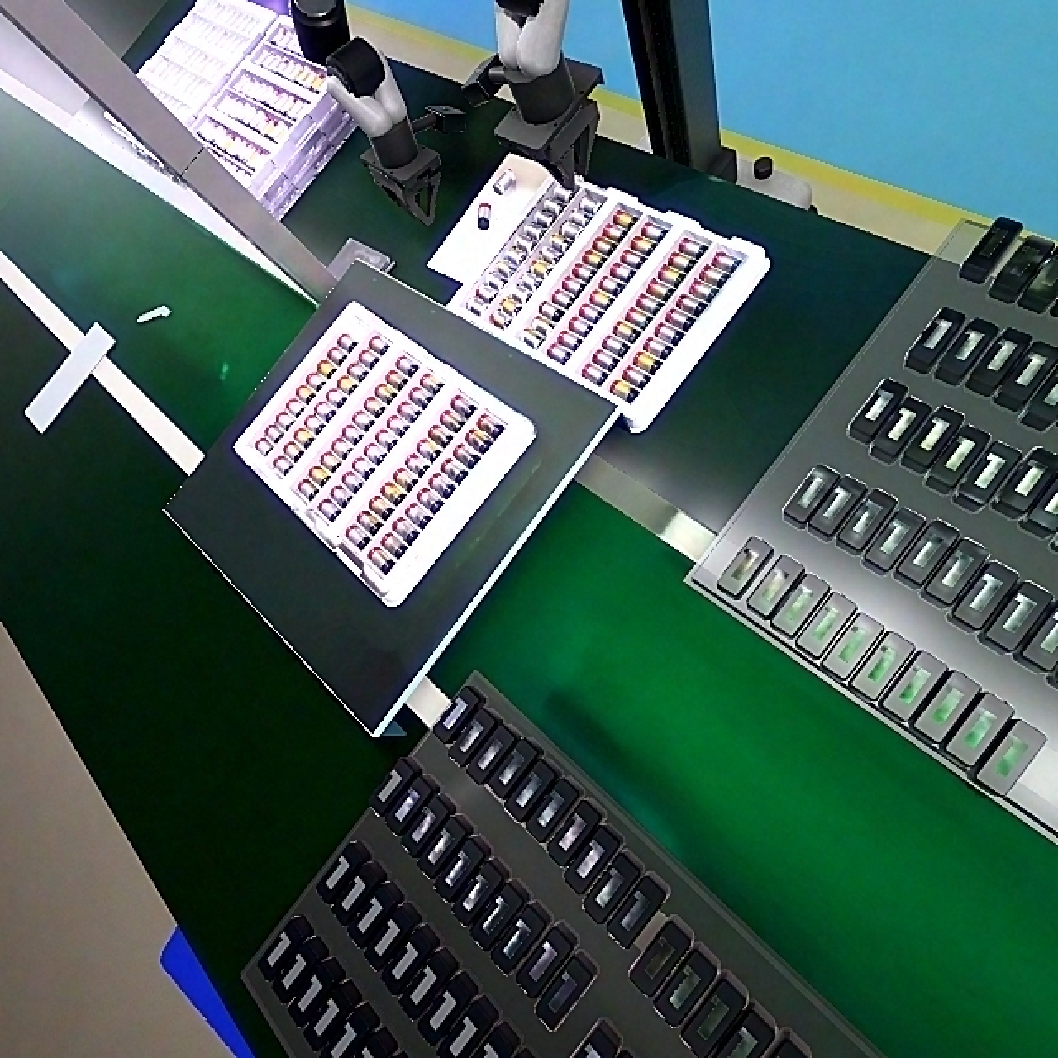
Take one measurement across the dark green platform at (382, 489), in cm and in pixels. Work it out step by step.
Physical size ≈ 46.0 cm
Opposite edges: (276, 633), (497, 335)
Size in pixels = √((497 - 276)² + (633 - 335)²) = 371 px
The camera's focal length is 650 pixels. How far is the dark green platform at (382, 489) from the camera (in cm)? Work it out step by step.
Distance = focal length · physical size / size in pixels = 650 · 46.0 / 371 = 80.6 cm
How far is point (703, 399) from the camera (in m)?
0.769
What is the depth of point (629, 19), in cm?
112.8
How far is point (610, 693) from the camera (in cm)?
71.1
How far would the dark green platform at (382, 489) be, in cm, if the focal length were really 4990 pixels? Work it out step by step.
Distance = focal length · physical size / size in pixels = 4990 · 46.0 / 371 = 618.7 cm
